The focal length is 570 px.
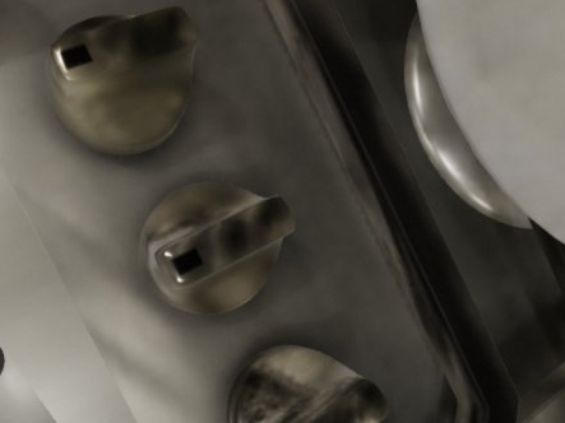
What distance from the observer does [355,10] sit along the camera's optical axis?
0.27 metres

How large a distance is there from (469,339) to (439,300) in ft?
0.06

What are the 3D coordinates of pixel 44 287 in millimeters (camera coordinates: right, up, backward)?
(-77, -25, -192)

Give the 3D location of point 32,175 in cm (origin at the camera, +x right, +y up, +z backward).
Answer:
(-8.2, 1.2, -19.6)

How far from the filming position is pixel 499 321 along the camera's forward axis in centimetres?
26.8

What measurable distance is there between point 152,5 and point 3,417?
14.9 centimetres

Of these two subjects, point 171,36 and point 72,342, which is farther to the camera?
point 72,342

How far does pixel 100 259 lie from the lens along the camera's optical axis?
0.20 metres

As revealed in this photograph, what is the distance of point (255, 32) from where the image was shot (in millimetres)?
228

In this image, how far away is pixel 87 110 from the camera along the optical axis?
17.5 centimetres

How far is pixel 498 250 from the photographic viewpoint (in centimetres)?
27.3

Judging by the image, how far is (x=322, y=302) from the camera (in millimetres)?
221

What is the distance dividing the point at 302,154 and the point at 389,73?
0.236ft

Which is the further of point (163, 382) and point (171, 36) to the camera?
point (163, 382)

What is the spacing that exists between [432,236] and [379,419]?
0.208ft

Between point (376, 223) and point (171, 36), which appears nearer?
point (171, 36)

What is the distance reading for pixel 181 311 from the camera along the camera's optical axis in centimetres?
20.4
